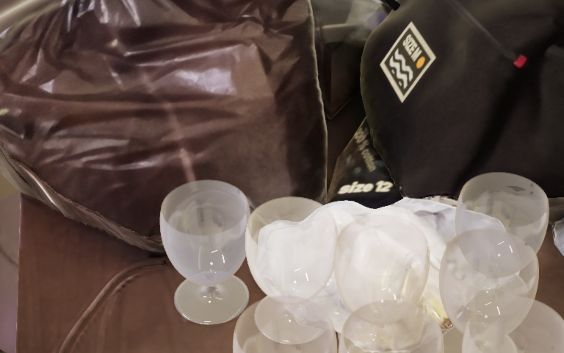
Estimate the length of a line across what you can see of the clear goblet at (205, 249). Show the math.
Real size ≈ 12.6 cm
Endpoints: (205, 179), (205, 324)
Size in pixels = 324 − 179 = 145 px
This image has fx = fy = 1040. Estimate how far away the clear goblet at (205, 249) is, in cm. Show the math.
Depth = focal length × real size / size in pixels = 1040 × 12.6 / 145 = 90.4 cm
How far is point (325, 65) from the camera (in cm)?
110.0
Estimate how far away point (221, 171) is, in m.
0.902
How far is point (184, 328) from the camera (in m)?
0.897
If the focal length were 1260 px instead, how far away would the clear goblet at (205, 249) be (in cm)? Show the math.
Depth = focal length × real size / size in pixels = 1260 × 12.6 / 145 = 109.5 cm
